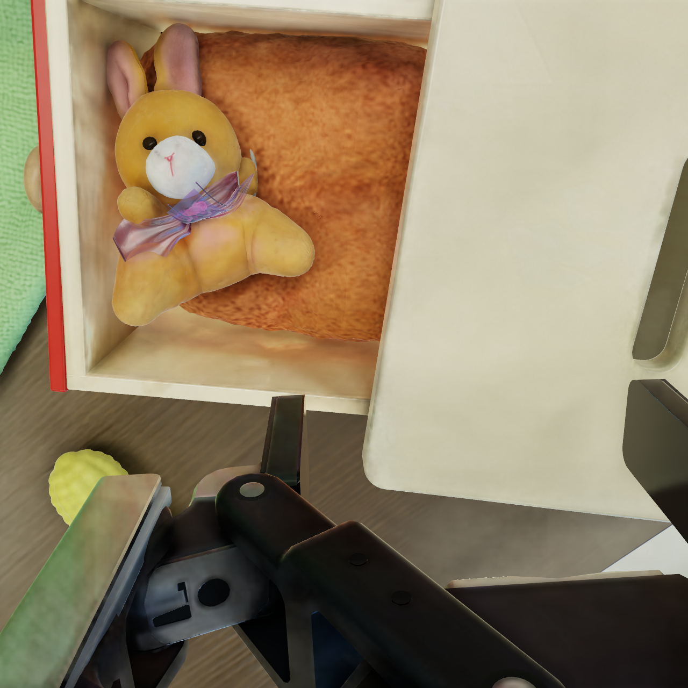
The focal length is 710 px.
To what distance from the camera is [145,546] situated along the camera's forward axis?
0.103 m

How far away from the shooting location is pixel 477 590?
3.73 inches

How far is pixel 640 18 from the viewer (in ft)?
0.541

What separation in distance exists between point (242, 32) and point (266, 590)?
179mm

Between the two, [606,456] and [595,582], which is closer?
[595,582]

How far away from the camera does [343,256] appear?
0.744 feet

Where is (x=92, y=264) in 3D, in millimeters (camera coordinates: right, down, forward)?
(-74, -23, 208)

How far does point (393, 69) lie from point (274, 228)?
0.059 meters

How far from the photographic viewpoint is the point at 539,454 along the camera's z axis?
0.201 metres

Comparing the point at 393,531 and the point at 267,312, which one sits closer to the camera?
the point at 267,312

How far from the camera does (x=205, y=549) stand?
0.111 metres

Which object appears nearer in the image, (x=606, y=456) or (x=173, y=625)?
(x=173, y=625)

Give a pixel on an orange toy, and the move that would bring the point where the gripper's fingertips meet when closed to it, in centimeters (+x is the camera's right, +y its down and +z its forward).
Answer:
[177, 184], offset (-7.2, -5.8, 1.8)

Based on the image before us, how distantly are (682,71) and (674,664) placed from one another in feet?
0.463

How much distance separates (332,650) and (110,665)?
29 mm

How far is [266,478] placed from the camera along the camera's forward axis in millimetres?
118

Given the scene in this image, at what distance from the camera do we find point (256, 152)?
0.721 ft

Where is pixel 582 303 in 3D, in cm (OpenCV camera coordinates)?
(6.3, -1.1, 18.7)
